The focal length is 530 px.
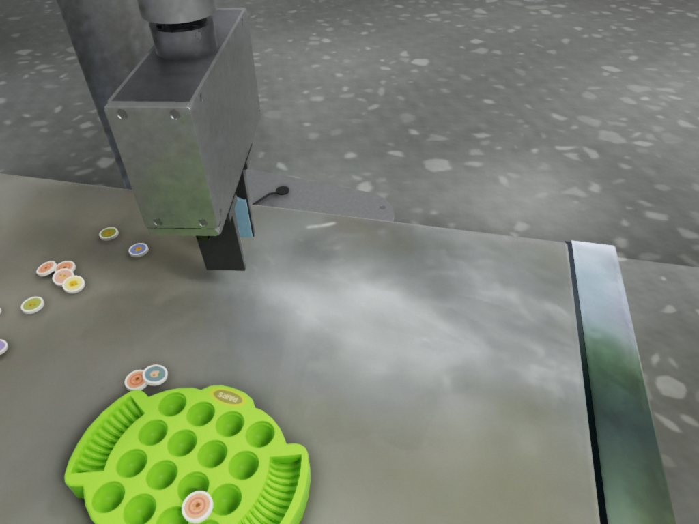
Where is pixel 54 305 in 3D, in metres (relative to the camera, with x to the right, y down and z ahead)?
(-0.246, 0.036, 0.439)

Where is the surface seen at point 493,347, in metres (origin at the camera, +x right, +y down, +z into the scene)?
(0.109, 0.065, 0.399)

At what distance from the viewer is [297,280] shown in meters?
0.456

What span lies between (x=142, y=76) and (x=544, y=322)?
332 millimetres

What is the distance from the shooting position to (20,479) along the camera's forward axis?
12.96 inches

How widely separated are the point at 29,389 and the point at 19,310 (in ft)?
0.287

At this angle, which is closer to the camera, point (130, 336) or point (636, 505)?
point (636, 505)

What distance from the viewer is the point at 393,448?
0.340m

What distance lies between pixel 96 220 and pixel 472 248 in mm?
367

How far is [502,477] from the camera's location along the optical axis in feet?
1.067

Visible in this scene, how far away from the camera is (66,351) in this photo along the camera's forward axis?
1.323 feet

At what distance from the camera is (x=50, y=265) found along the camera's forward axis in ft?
1.528

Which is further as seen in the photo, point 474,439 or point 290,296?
point 290,296

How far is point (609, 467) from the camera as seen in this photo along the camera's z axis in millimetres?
329

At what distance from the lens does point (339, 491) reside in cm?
32.0

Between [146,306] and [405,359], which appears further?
[146,306]

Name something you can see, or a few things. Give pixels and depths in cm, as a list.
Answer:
- round token [190,511]: 29.4 cm

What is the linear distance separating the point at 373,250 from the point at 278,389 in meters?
0.165
